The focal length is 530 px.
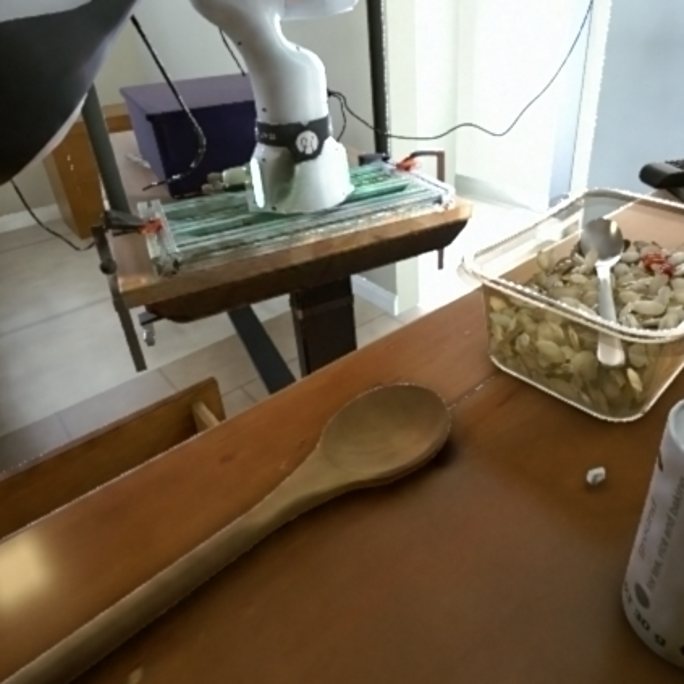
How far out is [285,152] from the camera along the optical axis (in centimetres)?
79.5

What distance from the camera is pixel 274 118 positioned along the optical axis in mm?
771

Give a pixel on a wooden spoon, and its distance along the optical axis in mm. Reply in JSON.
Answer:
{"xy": [374, 445], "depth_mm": 280}

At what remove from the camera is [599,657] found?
19.8 centimetres

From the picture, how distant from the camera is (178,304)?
32.11 inches

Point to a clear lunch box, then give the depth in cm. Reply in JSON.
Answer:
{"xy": [547, 354], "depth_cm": 29.2}

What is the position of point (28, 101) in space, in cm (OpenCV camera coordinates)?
(-12.3, -9.6, 20.9)

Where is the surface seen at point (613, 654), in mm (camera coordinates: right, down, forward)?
(98, 110, 198)

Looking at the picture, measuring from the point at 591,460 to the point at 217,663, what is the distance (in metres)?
0.19

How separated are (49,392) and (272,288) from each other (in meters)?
1.29

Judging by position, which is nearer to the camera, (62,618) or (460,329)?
(62,618)

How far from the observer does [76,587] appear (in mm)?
245

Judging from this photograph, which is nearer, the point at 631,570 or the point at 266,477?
the point at 631,570

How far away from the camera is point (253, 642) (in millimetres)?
218

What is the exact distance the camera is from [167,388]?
178.6 cm

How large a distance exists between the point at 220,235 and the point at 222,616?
66.0 centimetres

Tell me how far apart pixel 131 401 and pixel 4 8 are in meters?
1.66

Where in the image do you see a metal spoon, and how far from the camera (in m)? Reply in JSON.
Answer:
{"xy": [612, 246], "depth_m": 0.367}

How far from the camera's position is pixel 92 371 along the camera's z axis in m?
1.91

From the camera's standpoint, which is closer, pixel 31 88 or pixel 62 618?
pixel 31 88

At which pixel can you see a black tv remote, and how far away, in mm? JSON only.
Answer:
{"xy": [668, 177], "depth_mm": 525}
